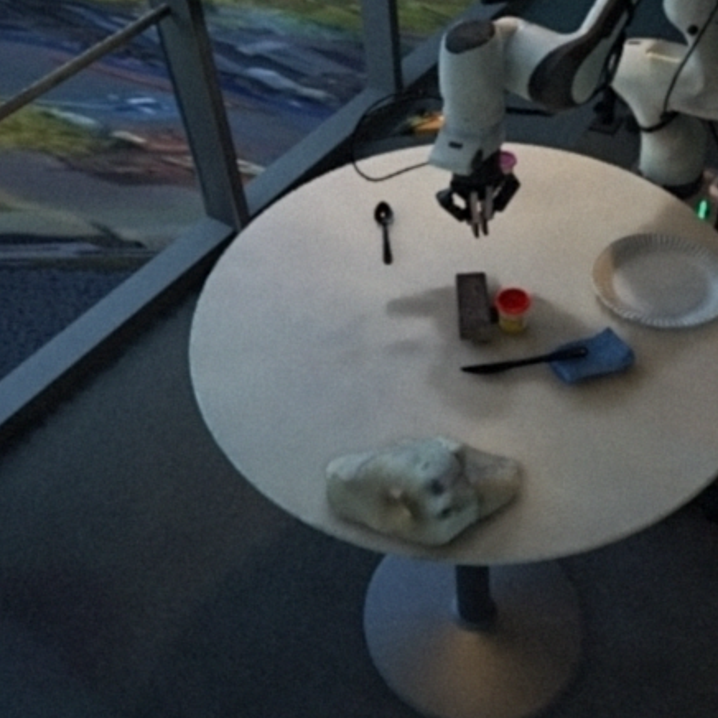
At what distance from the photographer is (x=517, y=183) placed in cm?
135.5

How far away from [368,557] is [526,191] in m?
1.166

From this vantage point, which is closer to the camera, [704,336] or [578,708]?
[704,336]

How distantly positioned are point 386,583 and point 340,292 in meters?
1.082

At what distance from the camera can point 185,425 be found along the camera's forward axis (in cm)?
277.4

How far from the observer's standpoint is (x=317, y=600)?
2.360m

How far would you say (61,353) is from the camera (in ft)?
9.597

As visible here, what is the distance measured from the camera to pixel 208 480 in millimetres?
2634

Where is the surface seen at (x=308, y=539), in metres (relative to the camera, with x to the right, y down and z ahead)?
(-0.138, 0.477, 2.477)

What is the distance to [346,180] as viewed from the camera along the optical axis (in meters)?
1.732

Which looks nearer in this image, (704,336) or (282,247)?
(704,336)

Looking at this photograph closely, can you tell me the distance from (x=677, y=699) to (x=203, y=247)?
2.035 metres

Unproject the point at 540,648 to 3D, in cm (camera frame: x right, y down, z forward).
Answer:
(42.4, 67.0, 221.6)

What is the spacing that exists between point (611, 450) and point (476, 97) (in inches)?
20.37

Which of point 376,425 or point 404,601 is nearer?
point 376,425

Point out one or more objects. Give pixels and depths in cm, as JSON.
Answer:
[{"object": "crumpled cloth towel", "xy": [422, 476], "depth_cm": 117.9}, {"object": "white paper plate", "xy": [672, 264], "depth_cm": 148.8}]

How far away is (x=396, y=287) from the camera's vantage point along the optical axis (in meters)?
1.522

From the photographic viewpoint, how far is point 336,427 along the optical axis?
4.400 feet
